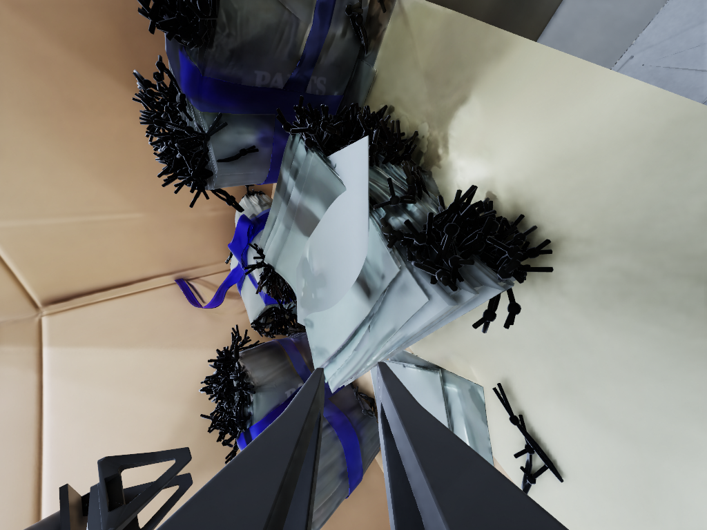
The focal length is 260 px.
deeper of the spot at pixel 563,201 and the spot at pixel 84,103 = The spot at pixel 84,103.
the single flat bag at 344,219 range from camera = 238 mm.
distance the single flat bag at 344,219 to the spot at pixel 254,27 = 185 mm.
